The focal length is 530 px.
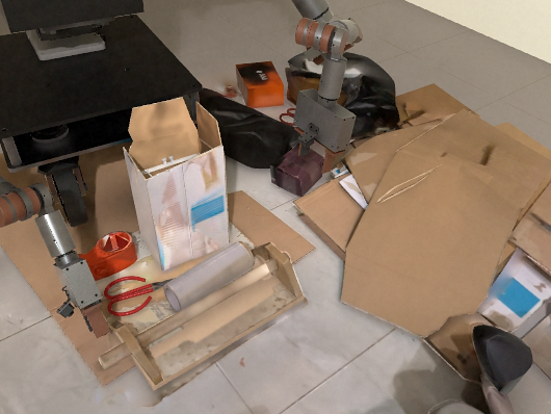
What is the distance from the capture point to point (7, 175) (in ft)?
5.508

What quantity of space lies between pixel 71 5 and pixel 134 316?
2.314ft

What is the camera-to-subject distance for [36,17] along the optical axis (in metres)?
1.152

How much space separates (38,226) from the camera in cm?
107.2

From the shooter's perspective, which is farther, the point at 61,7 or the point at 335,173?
the point at 335,173

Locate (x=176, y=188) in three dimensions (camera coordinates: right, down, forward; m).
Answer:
(-0.224, -0.043, 1.232)

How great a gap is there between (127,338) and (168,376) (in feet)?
0.385

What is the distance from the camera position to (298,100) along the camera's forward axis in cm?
118.8

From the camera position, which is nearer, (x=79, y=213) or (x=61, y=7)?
(x=61, y=7)

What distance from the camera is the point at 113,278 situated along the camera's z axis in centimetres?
135.3

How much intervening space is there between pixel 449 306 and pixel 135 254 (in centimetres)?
78.9

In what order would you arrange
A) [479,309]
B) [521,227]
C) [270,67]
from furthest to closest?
[270,67]
[521,227]
[479,309]

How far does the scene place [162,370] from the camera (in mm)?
1165

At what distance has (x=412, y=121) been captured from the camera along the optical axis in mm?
1754

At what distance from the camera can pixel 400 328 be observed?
124.6 centimetres

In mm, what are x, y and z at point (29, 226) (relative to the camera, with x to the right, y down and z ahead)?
(-666, 50, 1514)

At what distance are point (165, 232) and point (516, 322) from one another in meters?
0.846
